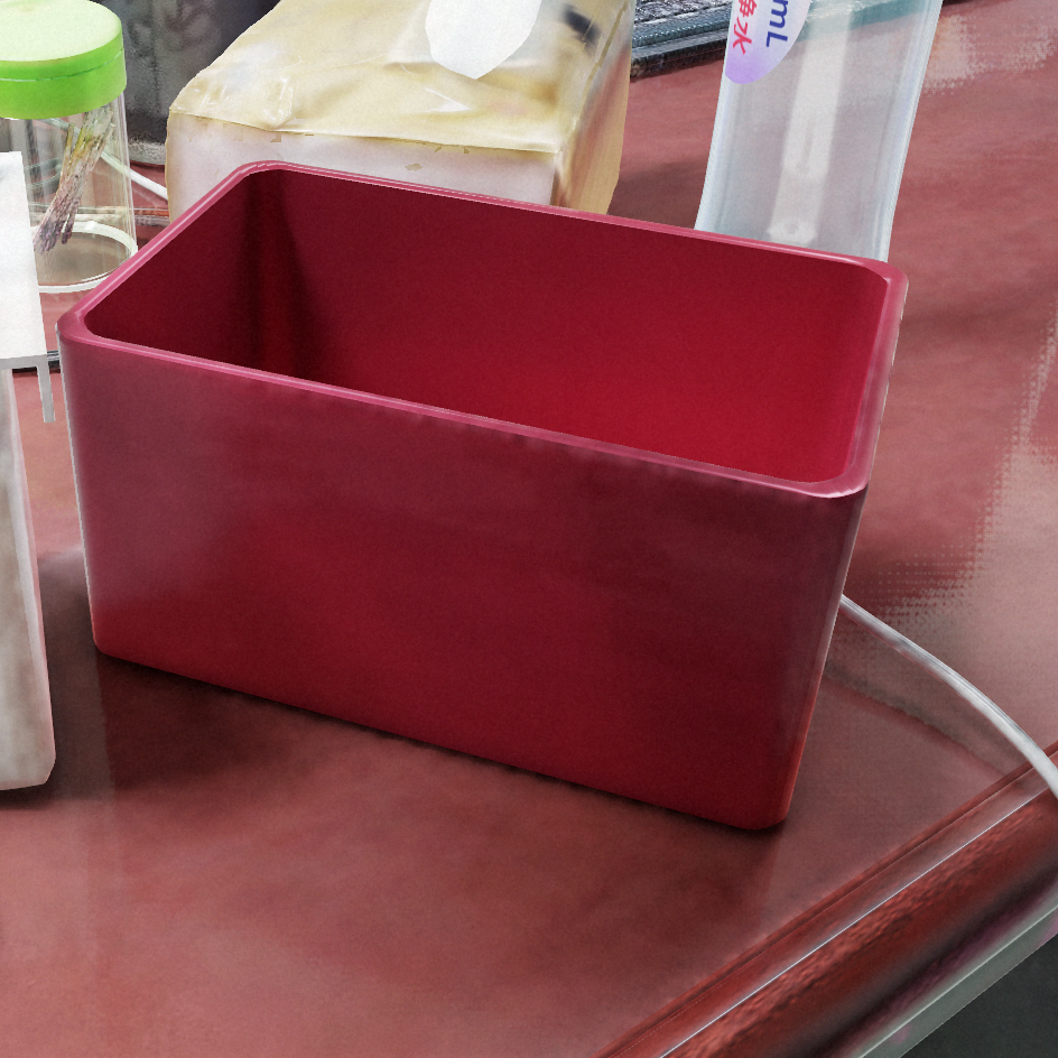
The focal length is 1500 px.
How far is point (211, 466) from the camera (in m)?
0.287
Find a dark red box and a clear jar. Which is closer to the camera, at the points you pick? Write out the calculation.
Dark red box: at (438, 507), depth: about 27.3 cm
Clear jar: at (71, 53), depth: about 42.3 cm
Depths: 27.3 < 42.3
Answer: dark red box
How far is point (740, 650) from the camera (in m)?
0.267
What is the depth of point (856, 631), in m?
0.342
